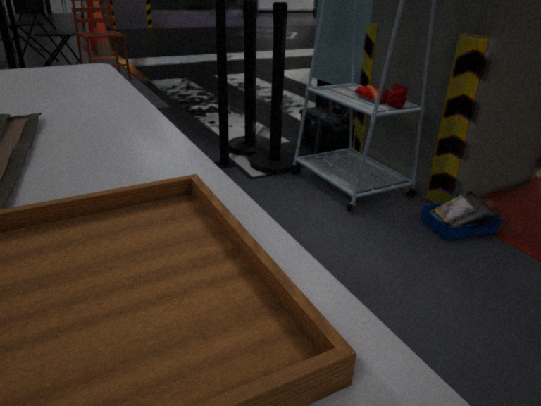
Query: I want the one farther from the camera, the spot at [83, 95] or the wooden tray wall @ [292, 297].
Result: the spot at [83, 95]
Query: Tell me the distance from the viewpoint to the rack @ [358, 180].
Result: 2047 millimetres
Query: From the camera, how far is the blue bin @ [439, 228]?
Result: 1927 millimetres
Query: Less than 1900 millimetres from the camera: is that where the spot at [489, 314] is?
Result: yes
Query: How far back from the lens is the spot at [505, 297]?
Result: 1574 millimetres
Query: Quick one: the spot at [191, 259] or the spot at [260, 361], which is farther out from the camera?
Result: the spot at [191, 259]
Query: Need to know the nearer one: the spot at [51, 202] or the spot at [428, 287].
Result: the spot at [51, 202]
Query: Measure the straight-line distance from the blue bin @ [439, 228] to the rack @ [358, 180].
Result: 415 millimetres
